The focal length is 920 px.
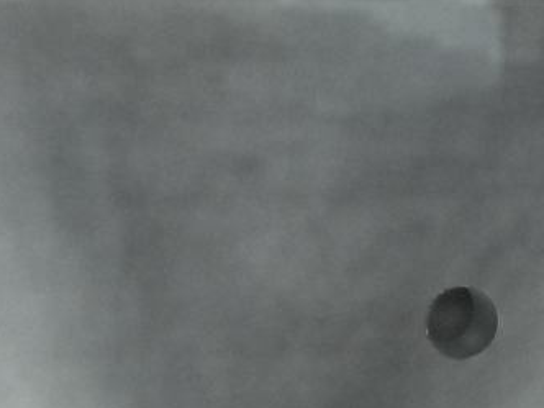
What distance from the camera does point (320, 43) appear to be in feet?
0.36

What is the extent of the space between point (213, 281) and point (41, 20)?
0.118 ft

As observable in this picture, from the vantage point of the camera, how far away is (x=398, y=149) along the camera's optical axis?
0.11 m

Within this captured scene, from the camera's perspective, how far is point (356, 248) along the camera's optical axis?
0.11 meters

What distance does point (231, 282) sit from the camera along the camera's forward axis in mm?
110

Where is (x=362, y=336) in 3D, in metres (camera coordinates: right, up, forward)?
(0.011, -0.016, 0.112)

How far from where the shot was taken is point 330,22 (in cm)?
10.9

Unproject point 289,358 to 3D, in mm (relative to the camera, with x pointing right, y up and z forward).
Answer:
(2, -19, 111)

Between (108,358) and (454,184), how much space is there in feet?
0.15

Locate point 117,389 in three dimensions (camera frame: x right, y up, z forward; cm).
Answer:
(-1.9, -2.2, 10.9)

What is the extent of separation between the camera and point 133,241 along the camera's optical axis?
0.355 ft

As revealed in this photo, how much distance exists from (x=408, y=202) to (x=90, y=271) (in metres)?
0.04

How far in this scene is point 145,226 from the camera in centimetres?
10.8

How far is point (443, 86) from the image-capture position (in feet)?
0.36

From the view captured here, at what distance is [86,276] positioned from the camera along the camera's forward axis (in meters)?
0.11
